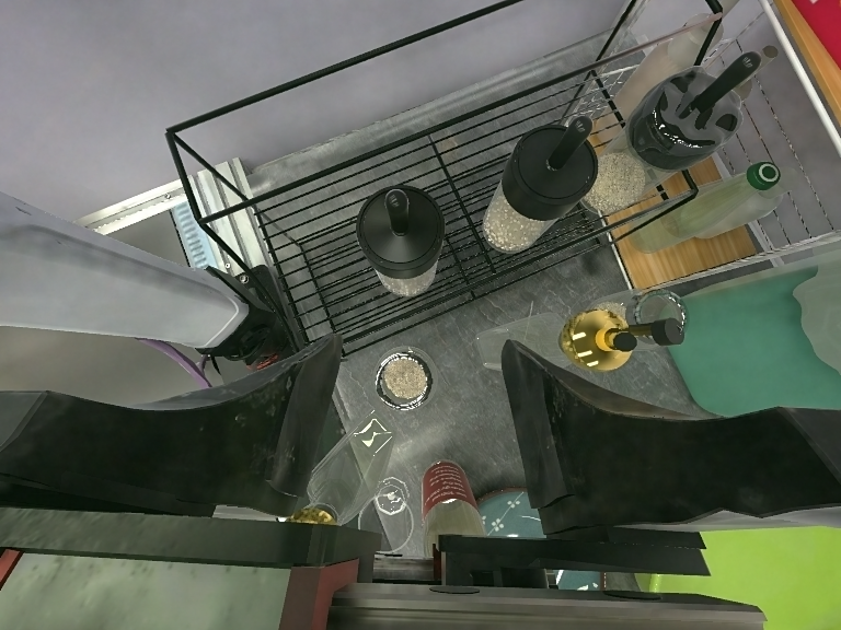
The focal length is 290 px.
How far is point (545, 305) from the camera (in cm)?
44.7
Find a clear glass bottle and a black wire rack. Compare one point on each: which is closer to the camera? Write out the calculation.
Clear glass bottle: pixel (361, 461), depth ≈ 25.6 cm
Black wire rack: pixel (311, 77), depth ≈ 21.9 cm
Comparison: 21.9 < 25.6
Closer: black wire rack
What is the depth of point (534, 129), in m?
0.208
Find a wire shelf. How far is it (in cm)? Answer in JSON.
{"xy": [663, 270], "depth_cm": 44.5}
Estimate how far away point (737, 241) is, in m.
0.452
